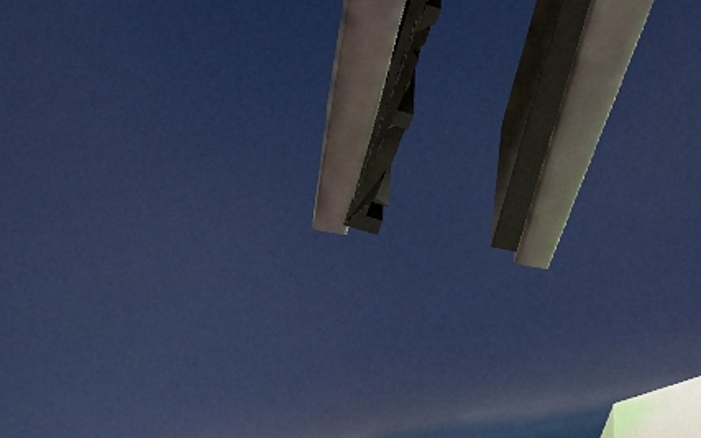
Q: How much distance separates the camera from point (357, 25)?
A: approx. 55.0 cm
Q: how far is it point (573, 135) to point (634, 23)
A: approx. 2.0 cm
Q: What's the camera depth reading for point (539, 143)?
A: approx. 56.3 cm
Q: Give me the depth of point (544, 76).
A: approx. 55.4 cm
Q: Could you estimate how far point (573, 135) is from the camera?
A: approx. 56.0 cm
